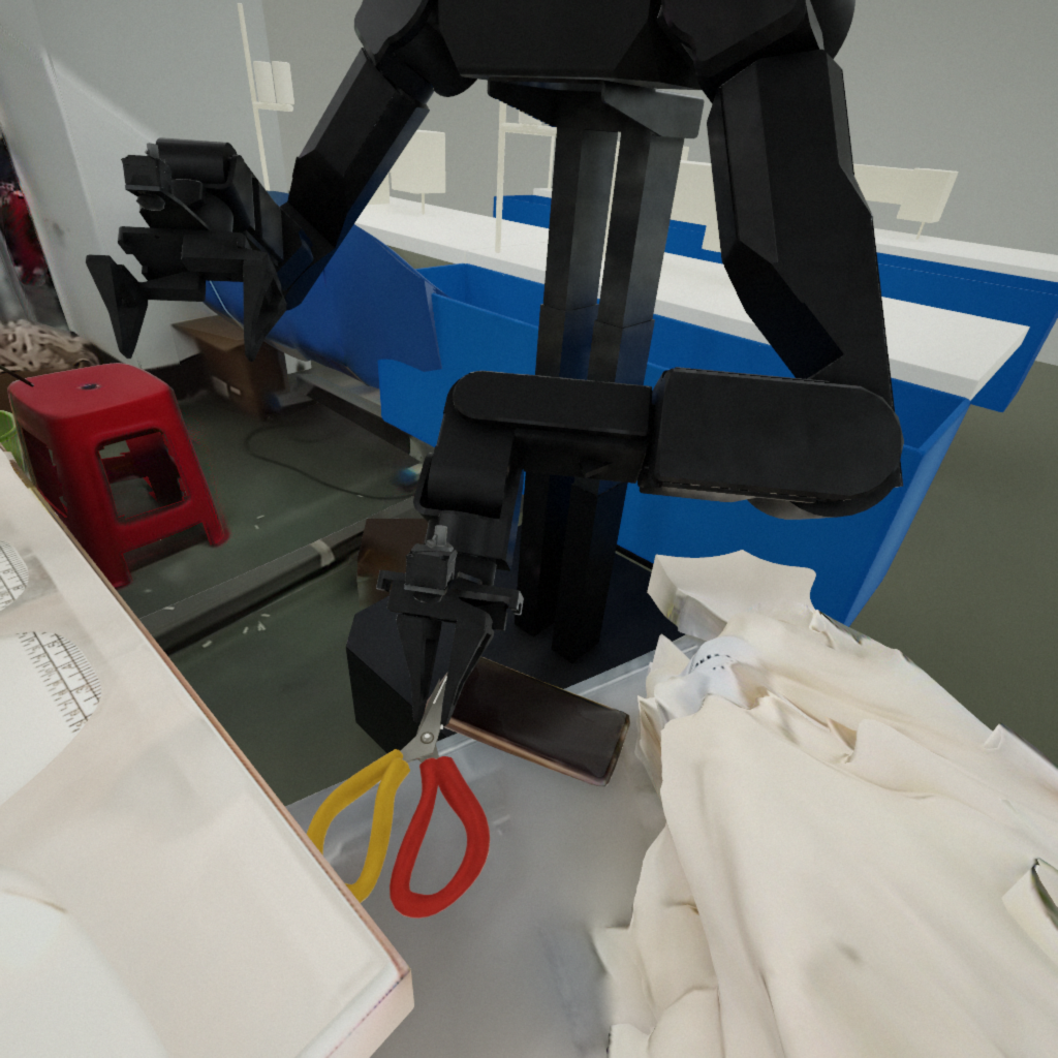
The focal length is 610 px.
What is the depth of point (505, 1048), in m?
0.315
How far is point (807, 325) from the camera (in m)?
0.455
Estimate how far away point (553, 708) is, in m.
0.490
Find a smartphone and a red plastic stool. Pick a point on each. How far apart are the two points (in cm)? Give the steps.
Smartphone: pixel (521, 728), depth ≈ 47.2 cm
Red plastic stool: pixel (95, 405), depth ≈ 141.5 cm
Gap across the image ≈ 109.6 cm
Depth gap = 141.5 - 47.2 = 94.3 cm
Straight-line distance = √(gap across the image² + depth gap²) = √(109.6² + 94.3²) = 144.6 cm
